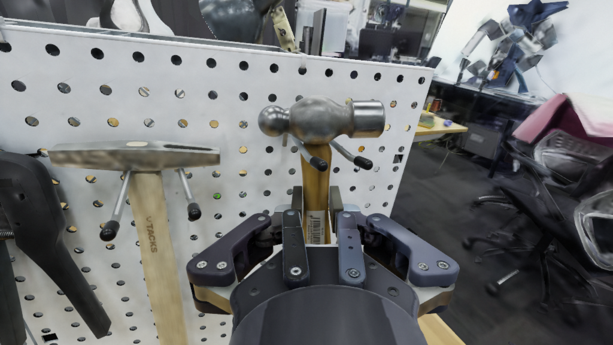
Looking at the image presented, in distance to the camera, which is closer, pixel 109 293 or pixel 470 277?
pixel 109 293

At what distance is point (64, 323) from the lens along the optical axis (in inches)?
11.30

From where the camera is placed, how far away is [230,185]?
0.892 ft

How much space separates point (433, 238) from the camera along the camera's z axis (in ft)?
6.129

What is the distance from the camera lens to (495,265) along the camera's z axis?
5.580 feet

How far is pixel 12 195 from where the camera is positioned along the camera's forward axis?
7.70 inches

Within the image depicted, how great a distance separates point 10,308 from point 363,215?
30.6cm

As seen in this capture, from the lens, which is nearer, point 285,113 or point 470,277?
point 285,113

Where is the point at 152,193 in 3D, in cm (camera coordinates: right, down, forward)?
(-11.7, 1.6, 20.5)

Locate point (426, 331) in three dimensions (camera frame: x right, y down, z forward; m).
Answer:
(0.204, 0.270, 0.457)

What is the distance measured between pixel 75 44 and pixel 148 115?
0.062m

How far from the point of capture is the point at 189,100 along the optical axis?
8.78 inches

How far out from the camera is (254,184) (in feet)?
0.914

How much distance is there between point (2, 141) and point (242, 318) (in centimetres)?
23.3

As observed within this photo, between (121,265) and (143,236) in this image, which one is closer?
(143,236)

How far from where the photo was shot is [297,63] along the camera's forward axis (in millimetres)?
233

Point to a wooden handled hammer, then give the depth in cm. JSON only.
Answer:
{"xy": [158, 259], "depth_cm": 23.5}

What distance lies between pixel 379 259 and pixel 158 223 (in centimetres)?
17.4
